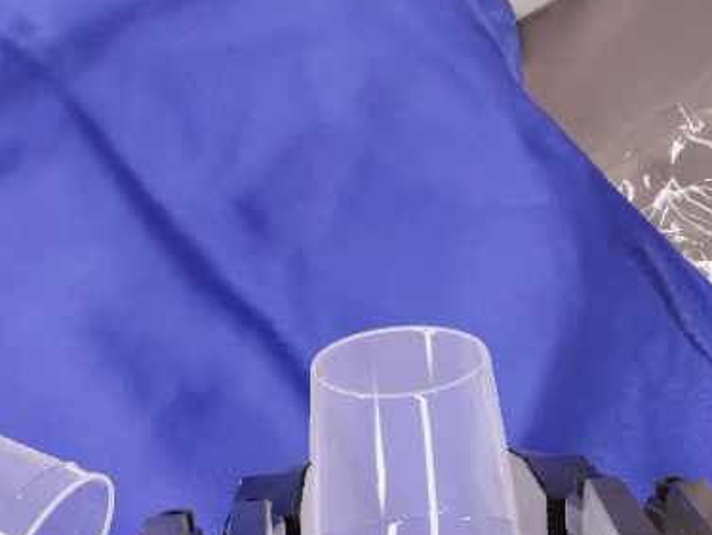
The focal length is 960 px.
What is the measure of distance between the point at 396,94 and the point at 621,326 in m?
0.109

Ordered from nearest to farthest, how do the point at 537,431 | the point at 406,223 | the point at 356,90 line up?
the point at 537,431 < the point at 406,223 < the point at 356,90

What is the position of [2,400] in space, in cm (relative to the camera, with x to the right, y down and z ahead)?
(-10.3, 3.9, 28.4)

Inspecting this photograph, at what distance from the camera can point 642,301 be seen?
0.298 metres

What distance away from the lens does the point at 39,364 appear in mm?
288

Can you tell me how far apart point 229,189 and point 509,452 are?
14.2 centimetres

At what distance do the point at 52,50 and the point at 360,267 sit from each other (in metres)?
0.126

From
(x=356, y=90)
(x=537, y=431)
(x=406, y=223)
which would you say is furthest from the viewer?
(x=356, y=90)

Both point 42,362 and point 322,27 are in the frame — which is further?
point 322,27

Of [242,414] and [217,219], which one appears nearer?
[242,414]

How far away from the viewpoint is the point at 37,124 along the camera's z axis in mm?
316

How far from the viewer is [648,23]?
0.424 meters

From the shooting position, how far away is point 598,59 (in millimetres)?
421

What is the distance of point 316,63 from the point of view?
0.333m

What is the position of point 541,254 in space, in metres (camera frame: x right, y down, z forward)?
(0.059, -0.004, 0.304)

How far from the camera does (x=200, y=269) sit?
30.2 centimetres

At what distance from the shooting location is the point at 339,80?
33.1 centimetres

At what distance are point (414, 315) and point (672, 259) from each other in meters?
0.085

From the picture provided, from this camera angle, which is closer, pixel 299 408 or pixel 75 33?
pixel 299 408

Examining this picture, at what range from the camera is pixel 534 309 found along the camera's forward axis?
0.296m

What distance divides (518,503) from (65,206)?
0.179m

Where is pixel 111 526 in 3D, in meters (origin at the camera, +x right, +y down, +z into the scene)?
(-0.068, 0.072, 0.269)

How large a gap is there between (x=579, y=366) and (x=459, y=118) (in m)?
0.094
